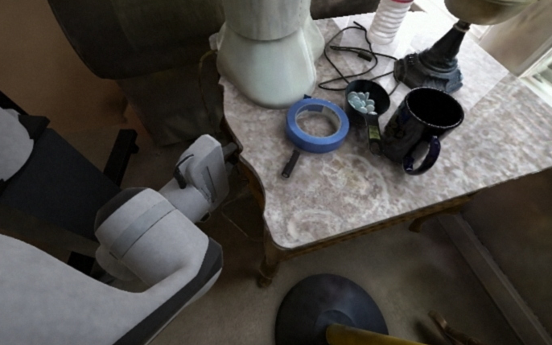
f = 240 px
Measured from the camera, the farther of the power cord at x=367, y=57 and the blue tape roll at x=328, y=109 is the power cord.
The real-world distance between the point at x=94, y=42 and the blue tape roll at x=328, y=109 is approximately 53cm.
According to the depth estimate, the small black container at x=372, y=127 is 40cm from the camera.
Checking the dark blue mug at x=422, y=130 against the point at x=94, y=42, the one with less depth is the dark blue mug at x=422, y=130.
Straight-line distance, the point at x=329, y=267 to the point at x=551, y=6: 87cm.
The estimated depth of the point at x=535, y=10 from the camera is 56cm.
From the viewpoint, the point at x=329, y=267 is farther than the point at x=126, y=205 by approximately 55cm.
